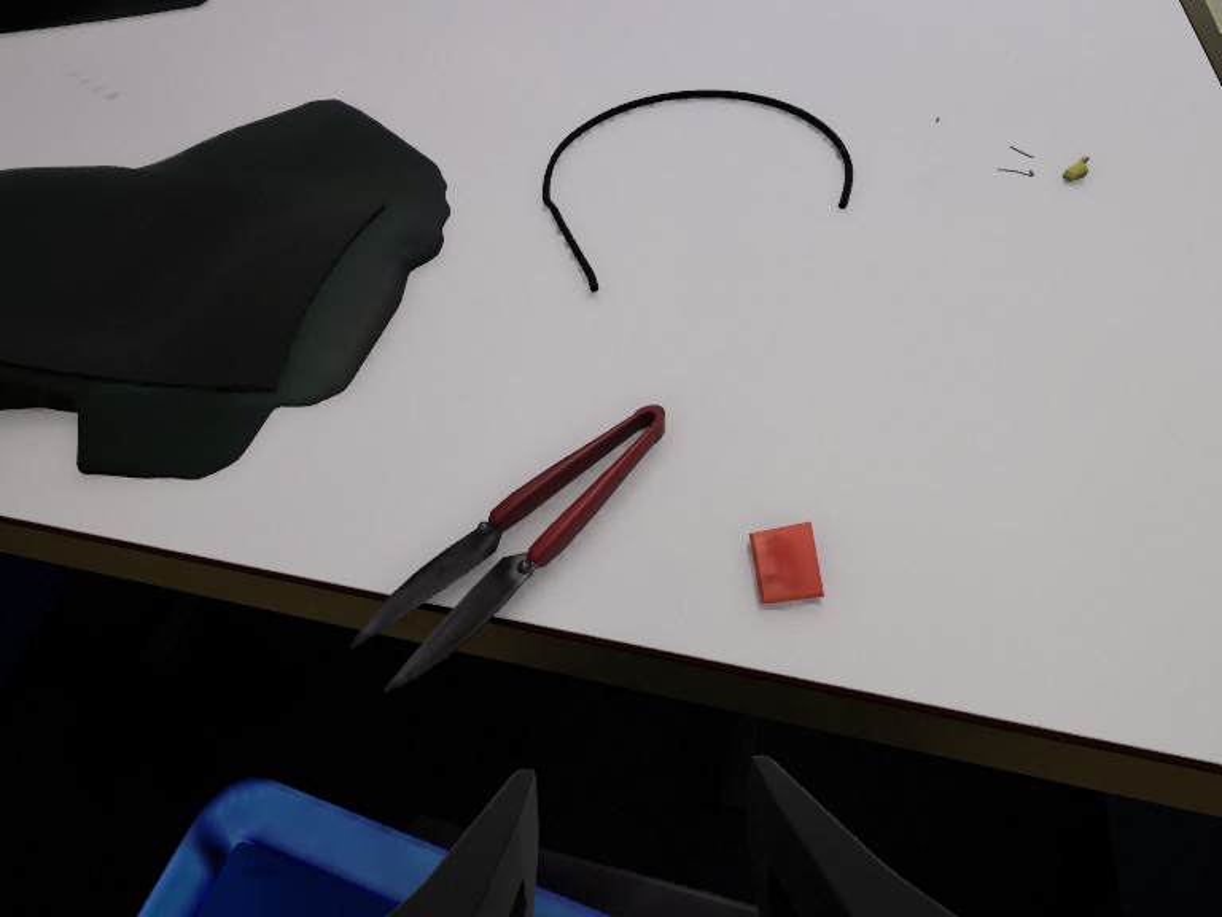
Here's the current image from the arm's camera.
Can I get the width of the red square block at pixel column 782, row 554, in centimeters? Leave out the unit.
1.7

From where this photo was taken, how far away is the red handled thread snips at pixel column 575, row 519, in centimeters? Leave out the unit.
18.9

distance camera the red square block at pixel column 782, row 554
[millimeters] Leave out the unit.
182

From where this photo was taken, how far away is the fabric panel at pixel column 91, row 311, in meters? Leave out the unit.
0.263

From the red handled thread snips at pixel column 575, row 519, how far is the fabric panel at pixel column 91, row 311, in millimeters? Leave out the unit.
221

